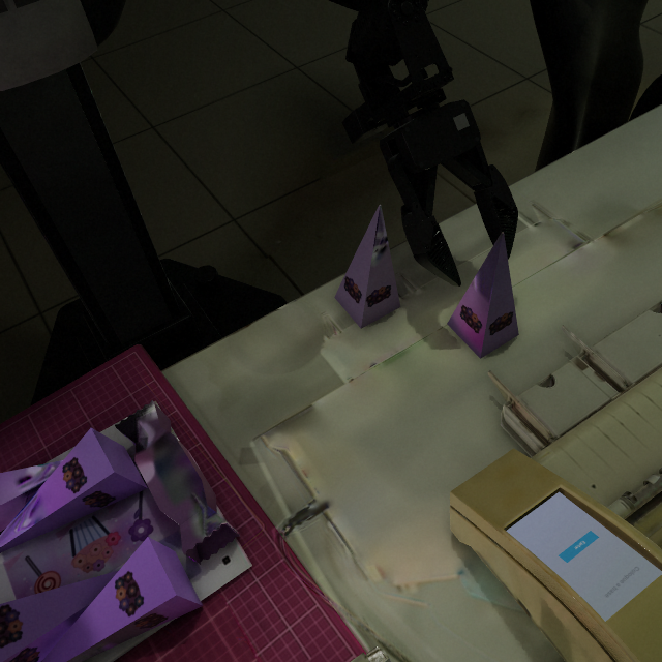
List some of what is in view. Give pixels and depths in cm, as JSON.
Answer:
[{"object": "candy-shaped box", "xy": [163, 457], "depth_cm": 57.4}, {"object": "paper pyramid", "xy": [483, 326], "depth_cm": 65.2}]

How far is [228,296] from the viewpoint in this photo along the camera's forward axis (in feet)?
4.456

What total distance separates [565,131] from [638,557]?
0.615m

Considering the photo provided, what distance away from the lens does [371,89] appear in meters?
0.645

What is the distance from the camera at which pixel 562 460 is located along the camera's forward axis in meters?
0.564

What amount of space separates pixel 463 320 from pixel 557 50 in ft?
1.285

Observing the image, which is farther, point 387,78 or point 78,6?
point 387,78

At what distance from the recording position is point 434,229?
0.616 metres

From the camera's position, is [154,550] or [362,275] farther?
[362,275]

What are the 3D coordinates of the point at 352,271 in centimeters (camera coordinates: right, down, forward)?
(2.4, -6.6, 69.2)

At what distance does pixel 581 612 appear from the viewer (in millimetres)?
408

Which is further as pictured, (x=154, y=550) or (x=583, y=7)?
(x=583, y=7)

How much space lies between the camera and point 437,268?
2.021 ft

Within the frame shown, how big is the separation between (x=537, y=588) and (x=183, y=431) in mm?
369

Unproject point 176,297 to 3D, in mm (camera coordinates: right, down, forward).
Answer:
(-304, -66, 1219)

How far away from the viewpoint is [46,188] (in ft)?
2.862

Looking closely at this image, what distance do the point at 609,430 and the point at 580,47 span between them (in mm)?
538

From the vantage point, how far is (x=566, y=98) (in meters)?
0.820
